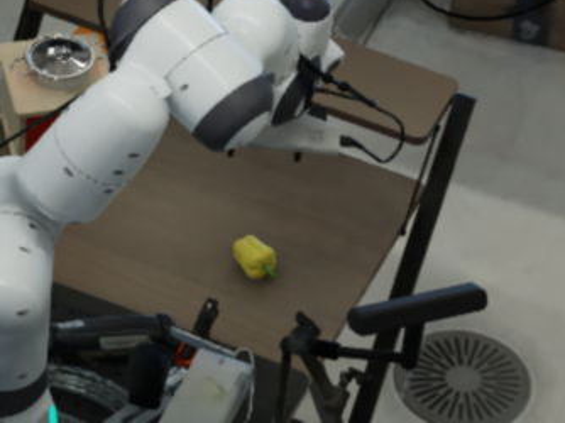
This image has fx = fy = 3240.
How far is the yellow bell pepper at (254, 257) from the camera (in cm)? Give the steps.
Actual size ≈ 6.1 cm
Opposite edges: (254, 236), (254, 279)
Size in pixels = 279 − 236 = 43 px
Depth = focal length × actual size ÷ size in pixels = 3240 × 6.1 ÷ 43 = 459.6 cm
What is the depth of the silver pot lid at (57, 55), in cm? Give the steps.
Actual size ≈ 9.7 cm
Opposite edges: (25, 55), (94, 55)
Size in pixels = 94 − 25 = 69 px
Depth = focal length × actual size ÷ size in pixels = 3240 × 9.7 ÷ 69 = 455.5 cm
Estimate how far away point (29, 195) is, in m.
3.76
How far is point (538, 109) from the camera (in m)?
5.92
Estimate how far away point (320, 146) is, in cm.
423.8
